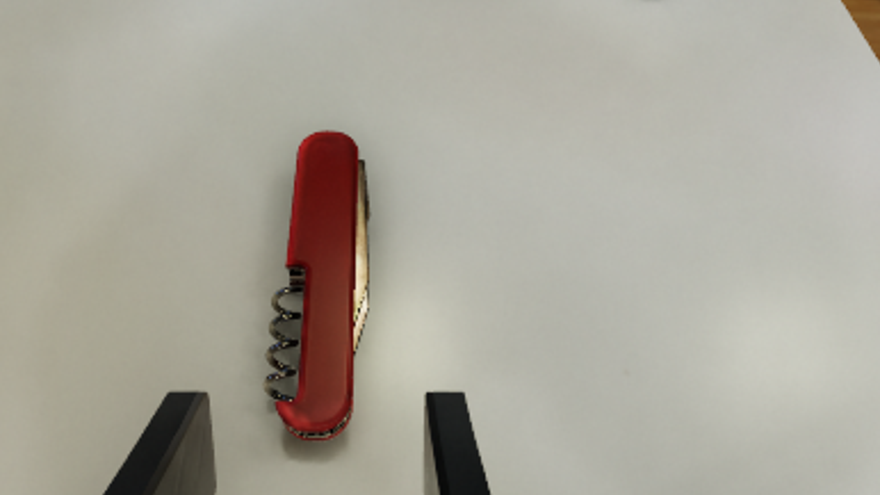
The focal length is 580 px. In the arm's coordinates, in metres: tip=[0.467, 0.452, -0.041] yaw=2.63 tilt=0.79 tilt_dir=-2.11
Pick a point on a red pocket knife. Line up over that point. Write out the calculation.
Red pocket knife: at (324, 167)
Where the gripper would land: (331, 469)
Offset right in the picture ≈ -0.005 m
Offset up in the picture ≈ 0.083 m
Picture right, in the arm's axes = (cos(yaw), sin(yaw)) = (cos(2.63), sin(2.63)) = (-0.872, 0.490)
Picture up, in the arm's axes = (-sin(yaw), cos(yaw)) = (-0.490, -0.872)
Move = offset right × picture right + offset up × picture up = -0.005 × (-0.872, 0.490) + 0.083 × (-0.490, -0.872) = (-0.036, -0.075) m
New position = tip + move = (0.467, 0.452) + (-0.036, -0.075) = (0.431, 0.377) m
Distance to move = √((-0.036)² + (-0.075)²) = 0.083 m
Lined up to begin with (within 0.02 m)? 0.083 ≥ 0.02, so no
